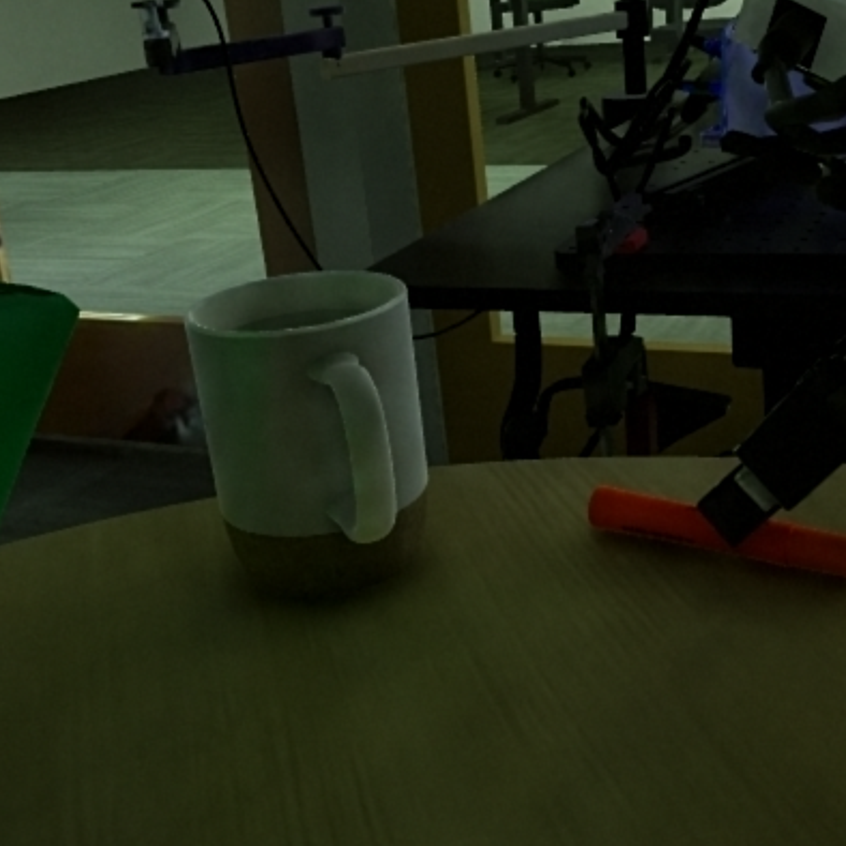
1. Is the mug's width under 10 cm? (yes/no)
Yes
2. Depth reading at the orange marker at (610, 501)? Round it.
The depth is 55 cm.
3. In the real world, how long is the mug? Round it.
That's around 14 cm.
